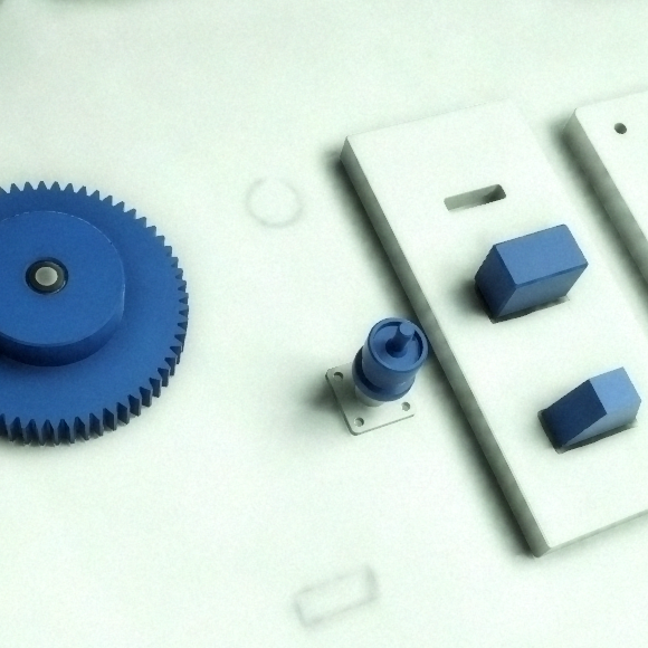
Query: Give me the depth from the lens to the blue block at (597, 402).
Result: 0.240 m.
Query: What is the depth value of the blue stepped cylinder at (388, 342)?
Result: 0.236 m.
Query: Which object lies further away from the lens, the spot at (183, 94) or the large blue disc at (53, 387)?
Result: The spot at (183, 94).
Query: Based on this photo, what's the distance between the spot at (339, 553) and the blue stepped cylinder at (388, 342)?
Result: 0.049 m.
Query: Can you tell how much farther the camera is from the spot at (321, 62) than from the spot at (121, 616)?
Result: 0.079 m.
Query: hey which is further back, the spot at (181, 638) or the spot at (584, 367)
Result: The spot at (584, 367).
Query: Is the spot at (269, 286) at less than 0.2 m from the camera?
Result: No.
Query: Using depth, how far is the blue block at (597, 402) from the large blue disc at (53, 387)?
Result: 0.120 m.
